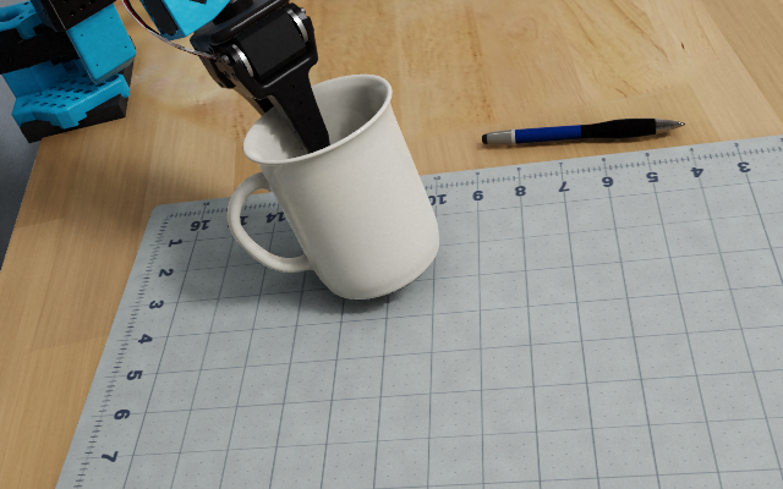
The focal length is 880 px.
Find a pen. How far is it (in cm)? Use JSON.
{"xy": [502, 137], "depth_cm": 55.7}
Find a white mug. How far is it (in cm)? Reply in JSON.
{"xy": [359, 193], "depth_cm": 43.2}
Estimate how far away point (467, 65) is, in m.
0.63
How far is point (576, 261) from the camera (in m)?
0.48
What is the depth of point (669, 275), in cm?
46.1
